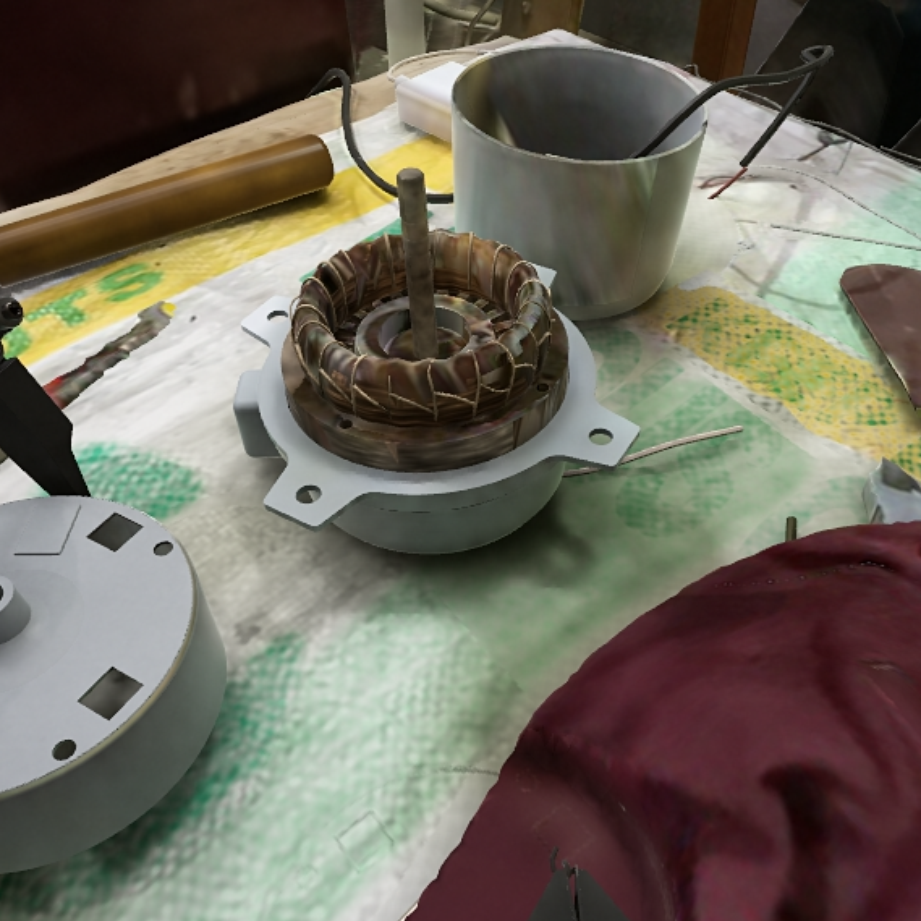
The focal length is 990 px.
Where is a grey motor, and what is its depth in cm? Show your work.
Location: (15, 607)
Endpoints: (61, 495), (61, 859)
Size in the image = 859 − 495 = 364 px
True size ≈ 10.4 cm
Depth = focal length × true size ÷ size in the image = 990 × 10.4 ÷ 364 = 28.3 cm
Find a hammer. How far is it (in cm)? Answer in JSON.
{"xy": [225, 185], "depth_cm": 47.4}
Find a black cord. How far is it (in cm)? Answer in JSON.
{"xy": [389, 190], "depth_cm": 51.5}
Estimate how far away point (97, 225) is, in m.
0.451
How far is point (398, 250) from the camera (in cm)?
35.1
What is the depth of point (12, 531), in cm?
29.2
